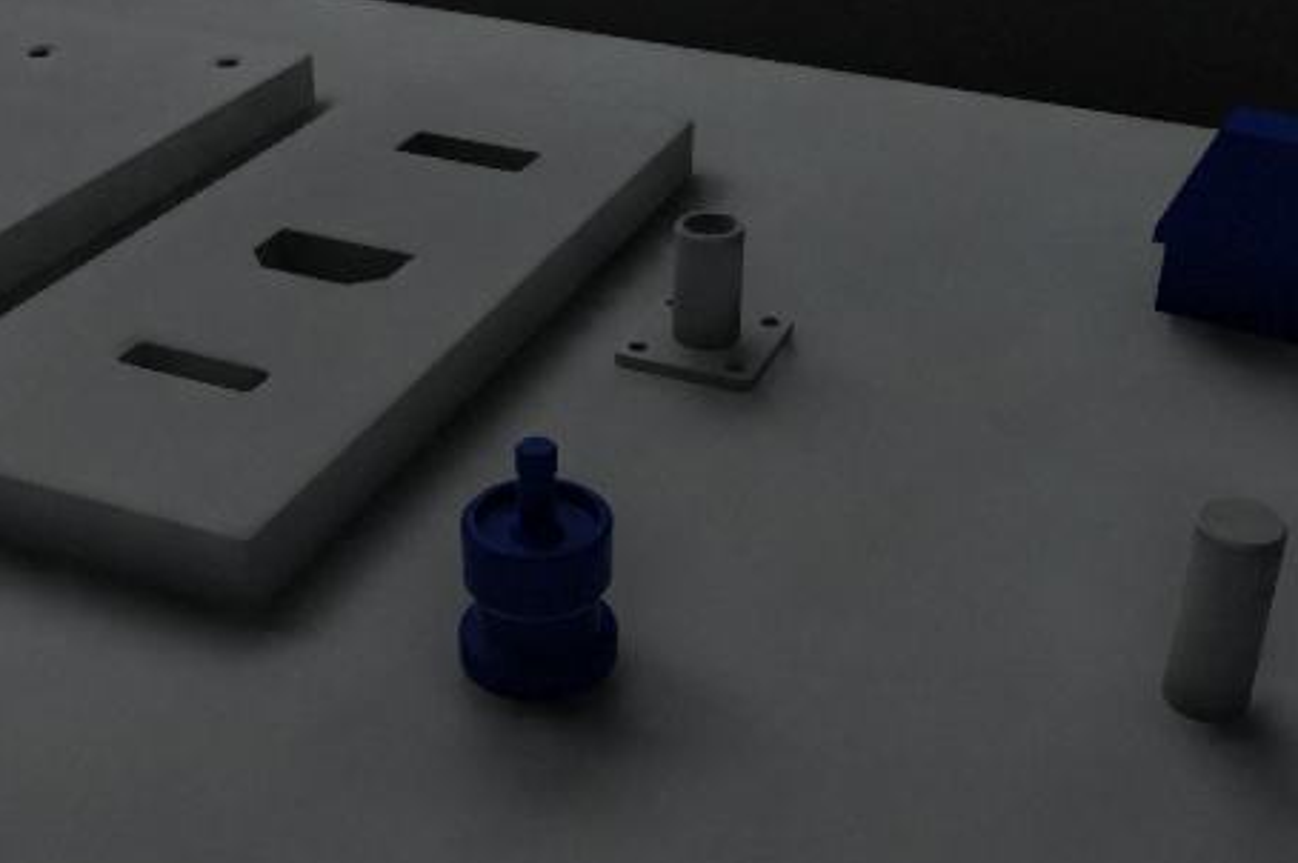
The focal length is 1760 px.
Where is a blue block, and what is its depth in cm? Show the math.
Location: (1225, 241)
Opposite edges: (1225, 328), (1278, 114)
Size in pixels = √((1278 - 1225)² + (328 - 114)²) = 220 px
Real size ≈ 2.7 cm
Depth = focal length × real size / size in pixels = 1760 × 2.7 / 220 = 21.6 cm
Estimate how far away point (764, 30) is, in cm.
34.0
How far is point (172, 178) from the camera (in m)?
0.251
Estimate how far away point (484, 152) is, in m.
0.248
